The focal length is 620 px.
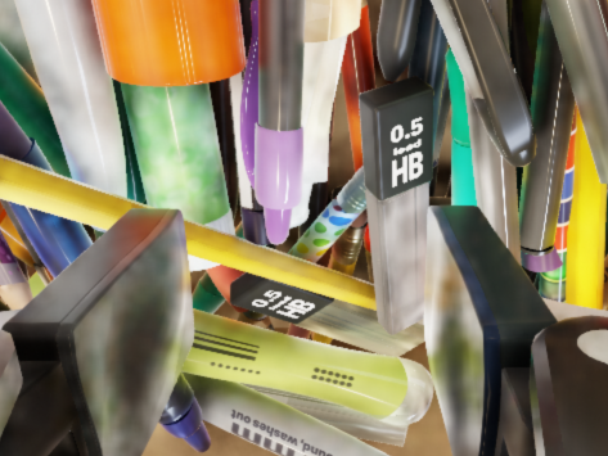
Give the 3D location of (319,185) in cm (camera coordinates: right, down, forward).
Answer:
(0.4, -1.2, 17.2)

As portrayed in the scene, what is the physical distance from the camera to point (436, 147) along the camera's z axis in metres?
0.163

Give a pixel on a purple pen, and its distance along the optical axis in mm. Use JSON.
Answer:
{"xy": [283, 28], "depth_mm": 112}

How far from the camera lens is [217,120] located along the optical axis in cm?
16.0

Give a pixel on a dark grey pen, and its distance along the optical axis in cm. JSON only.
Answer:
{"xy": [464, 14], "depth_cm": 10.2}

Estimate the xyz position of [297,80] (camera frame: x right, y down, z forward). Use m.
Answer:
(-0.001, -0.028, 0.118)

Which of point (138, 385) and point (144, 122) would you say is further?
point (144, 122)

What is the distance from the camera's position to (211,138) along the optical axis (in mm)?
148

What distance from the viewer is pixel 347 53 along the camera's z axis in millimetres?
144

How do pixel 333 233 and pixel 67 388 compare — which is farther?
pixel 333 233

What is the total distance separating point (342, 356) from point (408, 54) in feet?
0.288

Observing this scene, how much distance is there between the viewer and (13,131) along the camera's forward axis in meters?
0.118

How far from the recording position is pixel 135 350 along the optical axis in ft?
0.221

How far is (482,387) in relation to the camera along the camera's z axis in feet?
0.174

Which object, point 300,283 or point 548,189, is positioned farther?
point 300,283

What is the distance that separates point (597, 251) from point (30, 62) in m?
0.137

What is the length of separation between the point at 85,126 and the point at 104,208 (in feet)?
0.069

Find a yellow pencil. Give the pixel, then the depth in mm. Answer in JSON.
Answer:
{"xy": [9, 181], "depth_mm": 109}

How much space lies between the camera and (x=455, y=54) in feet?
0.360

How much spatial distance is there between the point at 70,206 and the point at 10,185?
11mm
